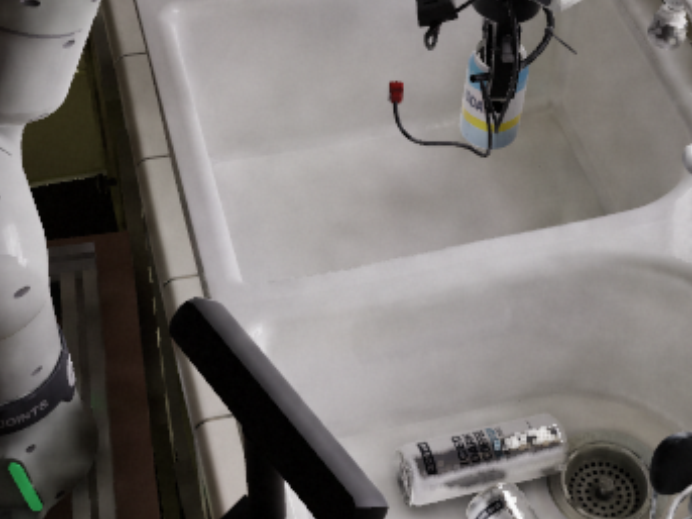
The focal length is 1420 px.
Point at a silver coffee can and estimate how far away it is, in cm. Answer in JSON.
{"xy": [509, 449], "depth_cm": 130.5}
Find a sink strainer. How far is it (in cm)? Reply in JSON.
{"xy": [604, 497], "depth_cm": 135.9}
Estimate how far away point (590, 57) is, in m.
1.65
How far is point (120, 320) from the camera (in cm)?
146.1
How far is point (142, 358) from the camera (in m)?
1.43
